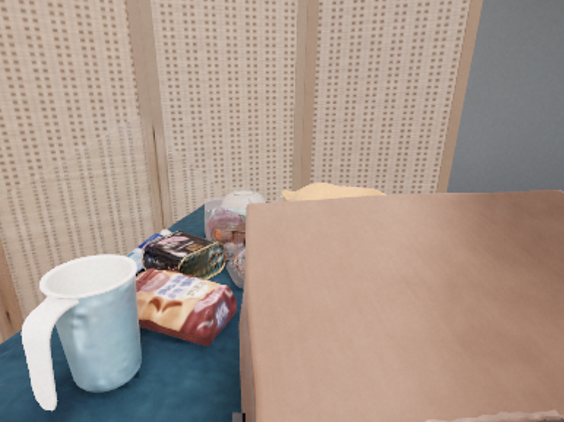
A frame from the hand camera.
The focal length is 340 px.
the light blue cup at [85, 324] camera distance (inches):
9.9
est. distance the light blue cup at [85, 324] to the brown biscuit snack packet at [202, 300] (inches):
5.0
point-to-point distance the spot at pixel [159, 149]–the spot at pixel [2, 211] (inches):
18.8
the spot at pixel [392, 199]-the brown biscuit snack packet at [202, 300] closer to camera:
spot at pixel [392, 199]
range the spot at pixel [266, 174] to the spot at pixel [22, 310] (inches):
35.4
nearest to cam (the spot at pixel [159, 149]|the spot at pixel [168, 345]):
spot at pixel [168, 345]
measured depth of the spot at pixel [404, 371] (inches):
5.1
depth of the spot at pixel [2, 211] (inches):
33.2
